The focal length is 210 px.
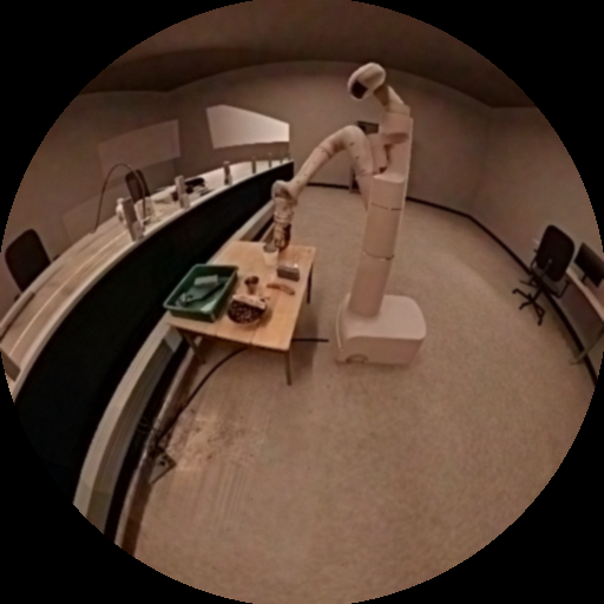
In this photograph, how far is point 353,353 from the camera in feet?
3.65

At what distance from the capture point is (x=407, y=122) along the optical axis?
467 millimetres

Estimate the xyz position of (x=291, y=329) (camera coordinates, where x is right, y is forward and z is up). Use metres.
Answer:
(-0.040, 0.826, -0.109)

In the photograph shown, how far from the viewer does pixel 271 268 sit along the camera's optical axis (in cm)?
114.2

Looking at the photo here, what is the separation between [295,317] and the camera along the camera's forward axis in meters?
0.87

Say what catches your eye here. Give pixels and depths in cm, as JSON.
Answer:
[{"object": "green tray", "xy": [195, 307], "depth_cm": 89.8}]

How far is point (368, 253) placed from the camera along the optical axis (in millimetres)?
844

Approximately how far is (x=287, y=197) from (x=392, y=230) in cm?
46.1

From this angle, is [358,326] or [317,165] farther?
[358,326]

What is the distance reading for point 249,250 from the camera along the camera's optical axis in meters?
1.29

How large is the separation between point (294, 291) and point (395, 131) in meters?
0.79

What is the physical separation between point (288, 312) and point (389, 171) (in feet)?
2.31

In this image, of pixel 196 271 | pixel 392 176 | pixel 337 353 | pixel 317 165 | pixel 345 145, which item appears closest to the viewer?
pixel 392 176

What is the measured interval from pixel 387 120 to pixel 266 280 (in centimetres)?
90.1

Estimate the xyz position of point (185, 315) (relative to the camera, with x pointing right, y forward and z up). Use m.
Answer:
(-0.505, 0.820, -0.059)

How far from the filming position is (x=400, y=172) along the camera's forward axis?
61.1 cm

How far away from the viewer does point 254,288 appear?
3.016 ft

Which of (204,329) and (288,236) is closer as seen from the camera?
(204,329)
